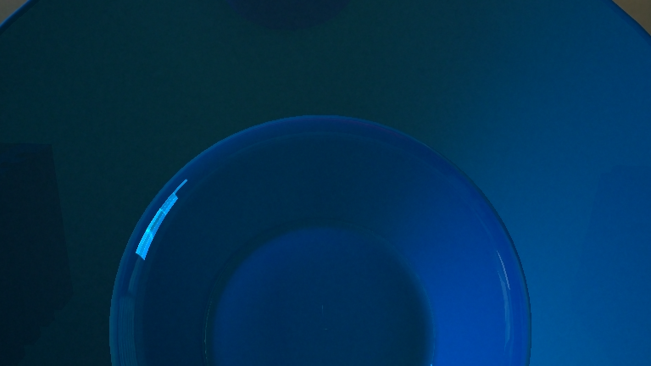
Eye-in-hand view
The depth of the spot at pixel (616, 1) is twenty-one centimetres.
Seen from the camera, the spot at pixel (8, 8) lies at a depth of twenty centimetres.
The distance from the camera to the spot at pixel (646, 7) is twenty-one centimetres.
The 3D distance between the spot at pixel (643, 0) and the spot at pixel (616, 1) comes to one centimetre.
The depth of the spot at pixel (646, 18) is twenty centimetres.
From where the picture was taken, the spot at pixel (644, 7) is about twenty-one centimetres away.
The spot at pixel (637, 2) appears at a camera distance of twenty-one centimetres.
